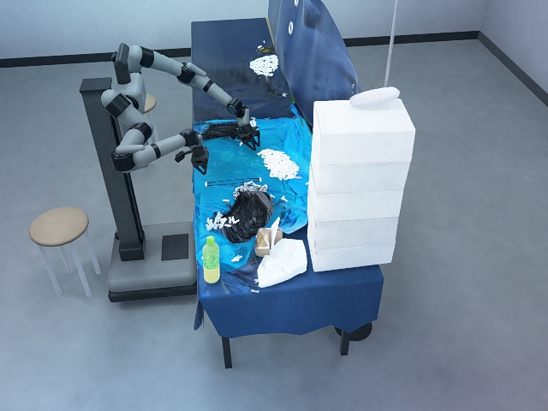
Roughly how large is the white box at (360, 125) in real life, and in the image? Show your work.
Actual size ≈ 33.7 cm
Edge pixels: (313, 128), (412, 123)
Size in the image = √((412 − 313)² + (128 − 123)²) = 99 px
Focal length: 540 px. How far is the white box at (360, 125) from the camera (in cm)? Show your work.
Distance from the camera = focal length × actual size ÷ size in the image = 540 × 33.7 ÷ 99 = 183.8 cm
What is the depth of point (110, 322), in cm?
290.1
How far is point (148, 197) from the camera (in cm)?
372.5
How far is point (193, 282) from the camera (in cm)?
291.0
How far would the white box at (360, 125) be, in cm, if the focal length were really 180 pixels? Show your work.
Distance from the camera = focal length × actual size ÷ size in the image = 180 × 33.7 ÷ 99 = 61.3 cm
